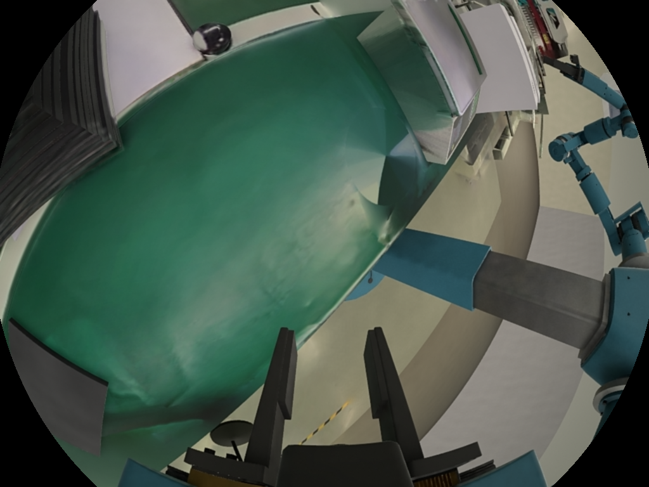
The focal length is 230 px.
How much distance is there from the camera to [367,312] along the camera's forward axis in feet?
5.019

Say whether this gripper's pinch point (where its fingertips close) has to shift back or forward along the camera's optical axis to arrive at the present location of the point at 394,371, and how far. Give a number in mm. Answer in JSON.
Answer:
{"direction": "back", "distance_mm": 30}

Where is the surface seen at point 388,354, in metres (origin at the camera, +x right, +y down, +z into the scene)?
(0.029, 0.050, 0.093)

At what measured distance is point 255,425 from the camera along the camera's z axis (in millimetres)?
62

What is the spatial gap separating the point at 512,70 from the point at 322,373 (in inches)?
70.94

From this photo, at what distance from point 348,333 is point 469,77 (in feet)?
4.960

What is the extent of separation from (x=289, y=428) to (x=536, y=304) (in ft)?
6.164

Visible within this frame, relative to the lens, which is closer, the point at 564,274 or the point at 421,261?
the point at 564,274

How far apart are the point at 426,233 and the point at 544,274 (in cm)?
39.4

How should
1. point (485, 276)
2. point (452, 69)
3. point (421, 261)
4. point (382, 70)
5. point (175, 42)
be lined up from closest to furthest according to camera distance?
point (175, 42) < point (452, 69) < point (382, 70) < point (485, 276) < point (421, 261)

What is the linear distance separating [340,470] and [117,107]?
1.049 ft

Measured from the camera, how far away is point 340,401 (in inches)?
64.26

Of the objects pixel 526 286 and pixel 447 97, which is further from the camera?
pixel 526 286

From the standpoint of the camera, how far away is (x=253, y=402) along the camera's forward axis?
1.183 meters

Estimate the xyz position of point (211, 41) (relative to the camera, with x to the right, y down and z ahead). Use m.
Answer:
(-0.130, -0.232, 0.168)

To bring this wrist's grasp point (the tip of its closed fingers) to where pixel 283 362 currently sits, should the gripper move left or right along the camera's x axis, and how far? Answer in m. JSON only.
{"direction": "left", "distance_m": 0.021}

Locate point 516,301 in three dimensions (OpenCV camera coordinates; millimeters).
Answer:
(437, 132, 381)

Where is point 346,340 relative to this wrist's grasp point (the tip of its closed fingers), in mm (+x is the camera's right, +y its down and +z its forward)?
(147, 611, 1365)

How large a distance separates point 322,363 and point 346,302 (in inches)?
18.23

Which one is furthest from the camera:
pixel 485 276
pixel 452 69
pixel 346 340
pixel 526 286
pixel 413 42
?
pixel 346 340

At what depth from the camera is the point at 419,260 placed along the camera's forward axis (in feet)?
2.011

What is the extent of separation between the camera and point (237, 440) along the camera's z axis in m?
1.128

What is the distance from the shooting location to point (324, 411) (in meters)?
1.558

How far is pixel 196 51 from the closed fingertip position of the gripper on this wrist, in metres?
0.327

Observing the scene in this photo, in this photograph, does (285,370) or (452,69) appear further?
(452,69)

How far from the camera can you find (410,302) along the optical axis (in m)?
1.797

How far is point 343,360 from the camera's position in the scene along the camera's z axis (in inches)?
59.70
